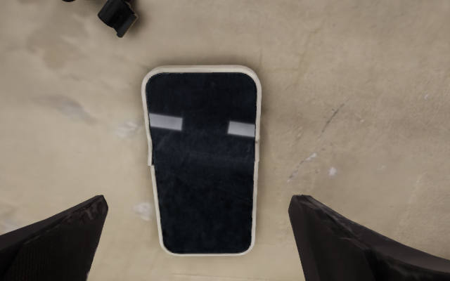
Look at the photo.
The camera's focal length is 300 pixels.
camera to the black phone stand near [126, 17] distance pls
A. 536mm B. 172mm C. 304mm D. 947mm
B. 172mm
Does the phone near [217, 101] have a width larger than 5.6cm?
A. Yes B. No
A. Yes
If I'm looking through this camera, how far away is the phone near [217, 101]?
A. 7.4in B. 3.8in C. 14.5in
A. 7.4in
